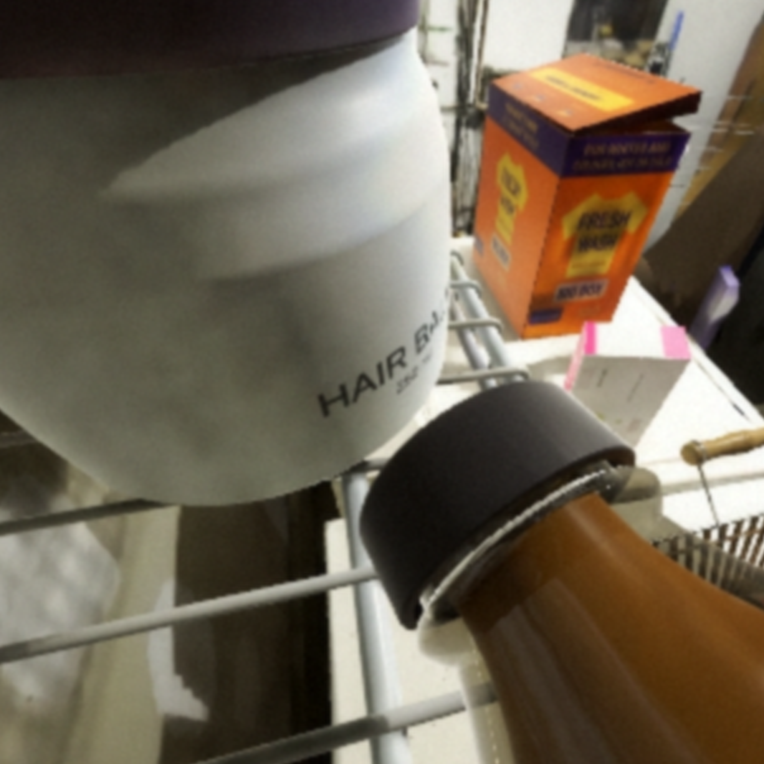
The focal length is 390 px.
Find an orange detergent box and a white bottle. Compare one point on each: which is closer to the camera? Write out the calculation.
Orange detergent box: pixel (555, 236), depth ≈ 51.0 cm
White bottle: pixel (213, 294), depth ≈ 4.8 cm
Compare the depths: 4.8 < 51.0
Answer: white bottle
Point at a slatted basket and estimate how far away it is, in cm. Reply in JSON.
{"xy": [737, 446], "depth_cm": 32.9}
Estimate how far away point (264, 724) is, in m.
0.744
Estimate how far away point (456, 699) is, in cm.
6.4
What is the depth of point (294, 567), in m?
1.139
